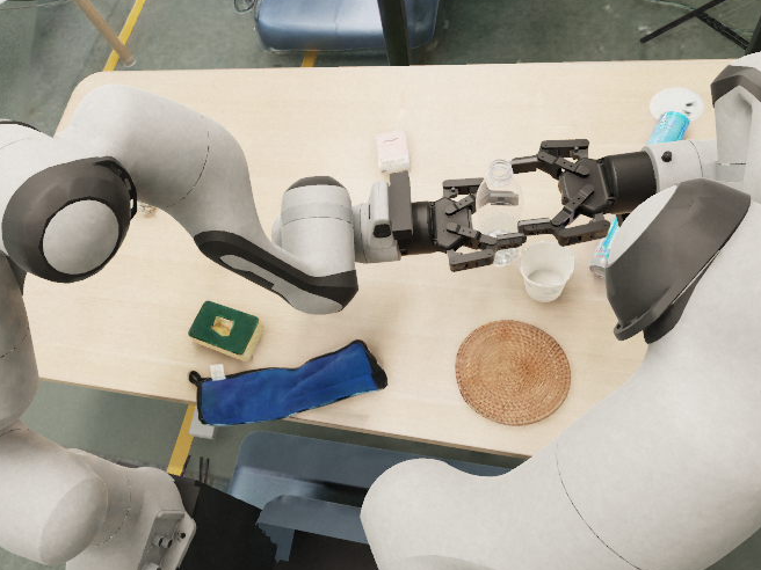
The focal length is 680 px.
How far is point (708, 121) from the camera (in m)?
1.075
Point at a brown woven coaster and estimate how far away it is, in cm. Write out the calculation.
Location: (529, 368)
Opposite edges: (455, 373), (570, 373)
Apparent size = 570 − 455 = 115 px
True size ≈ 15.7 cm
Distance = focal length × true size / apparent size = 680 × 15.7 / 115 = 92.8 cm
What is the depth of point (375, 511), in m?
0.584
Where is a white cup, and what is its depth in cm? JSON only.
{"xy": [550, 264], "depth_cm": 101.3}
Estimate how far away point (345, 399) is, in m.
1.019
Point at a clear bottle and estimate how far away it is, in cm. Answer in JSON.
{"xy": [492, 195], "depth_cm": 84.8}
